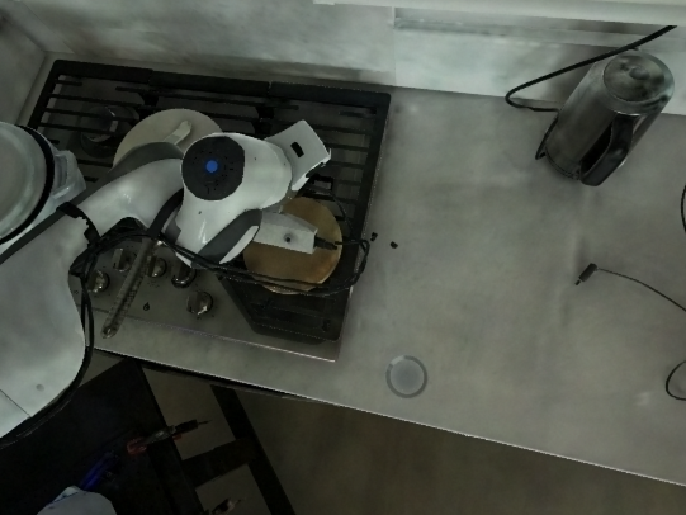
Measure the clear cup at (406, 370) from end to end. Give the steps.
Real size ≈ 7.1 cm
Edge pixels: (406, 353), (406, 399)
Size in pixels = 399 - 353 = 46 px
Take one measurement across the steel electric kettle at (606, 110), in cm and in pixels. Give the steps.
Real size ≈ 12.3 cm
Edge pixels: (575, 88), (641, 136)
Size in pixels = √((641 - 575)² + (136 - 88)²) = 82 px
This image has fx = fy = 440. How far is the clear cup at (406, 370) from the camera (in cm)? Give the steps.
Distance from the camera = focal length × real size / size in pixels = 440 × 7.1 / 46 = 67.9 cm
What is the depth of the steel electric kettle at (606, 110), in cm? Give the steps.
Distance from the camera = focal length × real size / size in pixels = 440 × 12.3 / 82 = 66.0 cm
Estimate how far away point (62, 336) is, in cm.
41.4
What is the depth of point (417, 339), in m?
0.762
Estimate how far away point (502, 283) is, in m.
0.767
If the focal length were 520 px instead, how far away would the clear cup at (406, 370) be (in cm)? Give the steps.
Distance from the camera = focal length × real size / size in pixels = 520 × 7.1 / 46 = 80.3 cm
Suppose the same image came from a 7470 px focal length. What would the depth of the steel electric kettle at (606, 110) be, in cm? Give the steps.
Distance from the camera = focal length × real size / size in pixels = 7470 × 12.3 / 82 = 1120.5 cm
